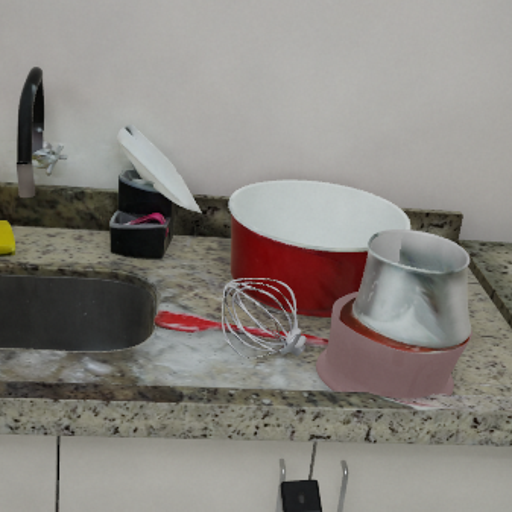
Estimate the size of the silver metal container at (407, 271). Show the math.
Actual span ≈ 15.0 cm
Opposite edges: (363, 275), (467, 300)
Span in pixels = √((467 − 363)² + (300 − 275)²) = 107 px
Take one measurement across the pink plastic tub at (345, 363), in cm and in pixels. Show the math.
Actual span ≈ 18.1 cm
Opposite edges: (329, 336), (452, 376)
Span in pixels = √((452 − 329)² + (376 − 336)²) = 129 px
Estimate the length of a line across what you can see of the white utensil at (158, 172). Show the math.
Actual span ≈ 19.9 cm
Opposite edges: (118, 132), (198, 212)
Span in pixels = √((198 − 118)² + (212 − 132)²) = 113 px
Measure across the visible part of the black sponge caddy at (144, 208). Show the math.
Actual span ≈ 13.8 cm
Opposite edges: (136, 258), (149, 180)
Span in pixels = √((149 − 136)² + (258 − 180)²) = 79 px
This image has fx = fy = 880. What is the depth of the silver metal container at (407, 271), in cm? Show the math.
Depth = focal length × actual span / span in pixels = 880 × 15.0 / 107 = 123.4 cm
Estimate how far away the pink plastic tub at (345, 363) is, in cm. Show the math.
Depth = focal length × actual span / span in pixels = 880 × 18.1 / 129 = 123.5 cm
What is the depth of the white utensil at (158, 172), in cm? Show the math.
Depth = focal length × actual span / span in pixels = 880 × 19.9 / 113 = 155.0 cm
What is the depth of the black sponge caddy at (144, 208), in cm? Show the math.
Depth = focal length × actual span / span in pixels = 880 × 13.8 / 79 = 153.7 cm
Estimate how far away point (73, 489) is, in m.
1.233
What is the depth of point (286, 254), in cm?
138.5
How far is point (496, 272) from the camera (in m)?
1.638
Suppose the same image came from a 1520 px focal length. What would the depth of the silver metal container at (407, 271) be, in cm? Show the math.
Depth = focal length × actual span / span in pixels = 1520 × 15.0 / 107 = 213.1 cm
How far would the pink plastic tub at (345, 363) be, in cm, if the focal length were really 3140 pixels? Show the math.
Depth = focal length × actual span / span in pixels = 3140 × 18.1 / 129 = 440.6 cm
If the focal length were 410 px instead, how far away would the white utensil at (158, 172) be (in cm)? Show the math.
Depth = focal length × actual span / span in pixels = 410 × 19.9 / 113 = 72.2 cm
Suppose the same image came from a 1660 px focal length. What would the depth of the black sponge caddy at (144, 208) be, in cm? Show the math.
Depth = focal length × actual span / span in pixels = 1660 × 13.8 / 79 = 290.0 cm
